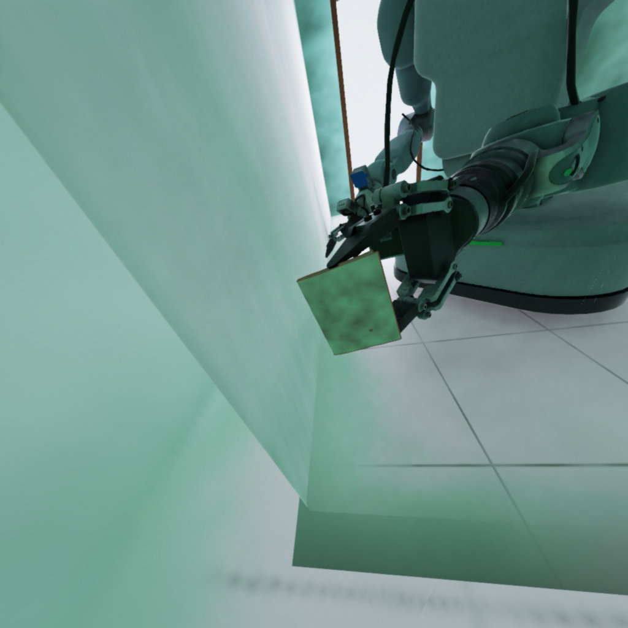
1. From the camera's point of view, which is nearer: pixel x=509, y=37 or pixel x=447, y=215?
Pixel x=447, y=215
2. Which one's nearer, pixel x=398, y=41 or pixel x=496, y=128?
Pixel x=398, y=41
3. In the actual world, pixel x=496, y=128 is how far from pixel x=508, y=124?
About 1.2 centimetres
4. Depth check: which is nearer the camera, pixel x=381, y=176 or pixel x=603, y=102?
Pixel x=603, y=102
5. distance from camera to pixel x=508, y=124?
About 22.2 centimetres
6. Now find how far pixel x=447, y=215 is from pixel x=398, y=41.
About 18.0 centimetres
